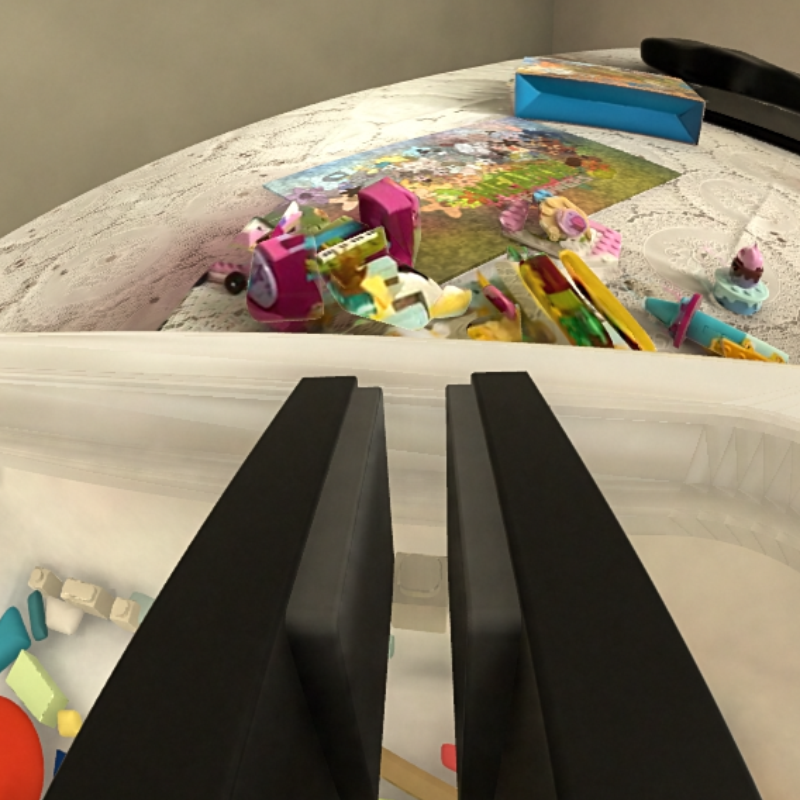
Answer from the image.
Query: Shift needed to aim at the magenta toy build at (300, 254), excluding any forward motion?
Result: 5.2 cm to the left, then 0.8 cm up
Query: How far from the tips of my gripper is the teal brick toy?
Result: approximately 22.1 cm
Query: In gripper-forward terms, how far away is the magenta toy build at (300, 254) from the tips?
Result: approximately 16.9 cm
